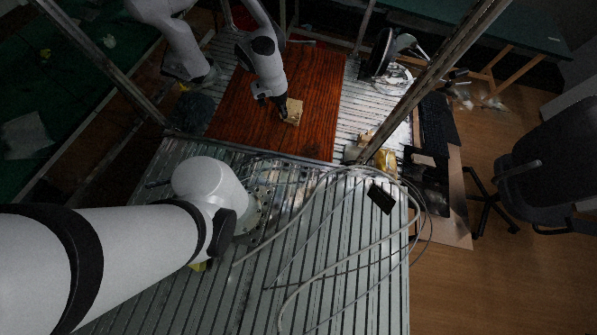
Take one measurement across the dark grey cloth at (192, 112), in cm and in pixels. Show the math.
Physical size ≈ 17.8 cm
Edges: (175, 104), (209, 121)
Size in the image = √((209 − 175)² + (121 − 104)²) = 38 px
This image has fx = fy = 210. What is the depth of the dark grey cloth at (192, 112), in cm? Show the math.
Depth = focal length × physical size / size in the image = 210 × 17.8 / 38 = 98.4 cm
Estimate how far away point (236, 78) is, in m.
1.147
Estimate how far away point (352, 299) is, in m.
0.720
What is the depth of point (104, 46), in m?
1.136
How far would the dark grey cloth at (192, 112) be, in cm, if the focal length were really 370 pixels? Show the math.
Depth = focal length × physical size / size in the image = 370 × 17.8 / 38 = 173.3 cm
